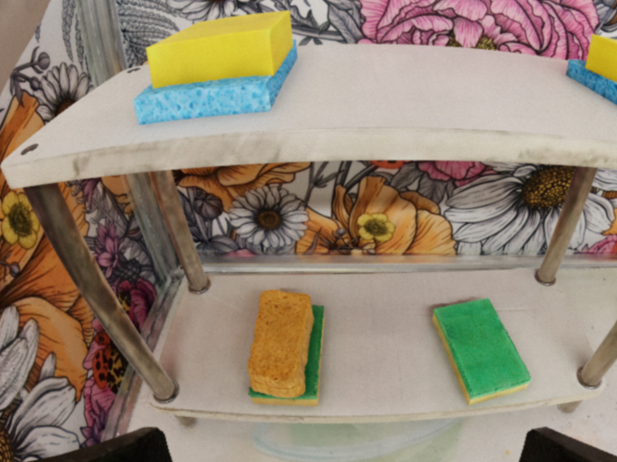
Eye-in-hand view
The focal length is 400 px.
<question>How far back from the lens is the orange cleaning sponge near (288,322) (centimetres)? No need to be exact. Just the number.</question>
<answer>38</answer>
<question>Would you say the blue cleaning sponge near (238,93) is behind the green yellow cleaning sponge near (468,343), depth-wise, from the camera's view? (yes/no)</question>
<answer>no</answer>
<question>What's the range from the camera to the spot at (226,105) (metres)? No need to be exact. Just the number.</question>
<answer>0.20</answer>
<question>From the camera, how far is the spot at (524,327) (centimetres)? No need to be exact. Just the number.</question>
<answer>40</answer>
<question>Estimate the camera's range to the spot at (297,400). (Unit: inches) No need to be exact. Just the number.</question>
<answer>14</answer>
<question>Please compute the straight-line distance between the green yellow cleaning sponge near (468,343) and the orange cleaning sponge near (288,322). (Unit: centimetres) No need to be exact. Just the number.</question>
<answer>18</answer>
